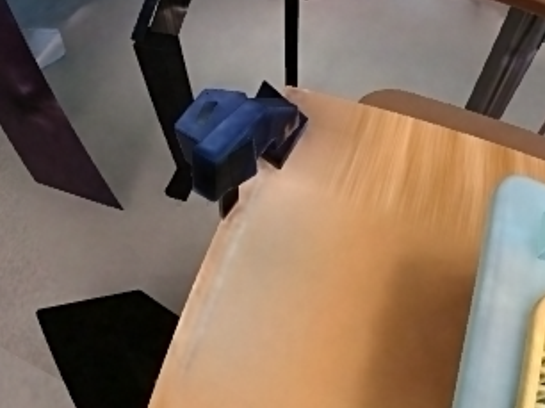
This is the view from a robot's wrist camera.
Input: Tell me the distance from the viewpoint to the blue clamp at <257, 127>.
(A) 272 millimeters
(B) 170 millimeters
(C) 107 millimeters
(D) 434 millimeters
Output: (A)
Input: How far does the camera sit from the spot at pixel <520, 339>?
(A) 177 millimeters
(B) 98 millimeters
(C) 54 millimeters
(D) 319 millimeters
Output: (A)
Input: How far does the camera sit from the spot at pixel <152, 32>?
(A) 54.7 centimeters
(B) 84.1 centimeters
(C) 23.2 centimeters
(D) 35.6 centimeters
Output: (B)
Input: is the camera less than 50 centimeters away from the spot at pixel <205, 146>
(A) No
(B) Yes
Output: (B)
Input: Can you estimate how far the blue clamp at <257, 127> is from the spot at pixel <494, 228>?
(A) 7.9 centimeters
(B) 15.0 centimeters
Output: (B)
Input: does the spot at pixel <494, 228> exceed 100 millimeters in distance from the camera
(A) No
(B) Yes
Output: (B)
